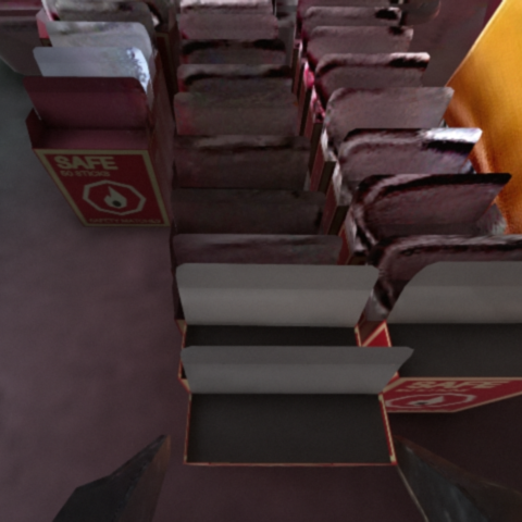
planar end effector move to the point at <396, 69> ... Right by 0.071 m, then up by 0.160 m
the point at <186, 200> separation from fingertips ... 0.090 m
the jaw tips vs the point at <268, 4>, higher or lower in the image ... Lower
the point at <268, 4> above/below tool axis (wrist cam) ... Up by 0.217 m
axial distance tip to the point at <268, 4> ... 0.108 m
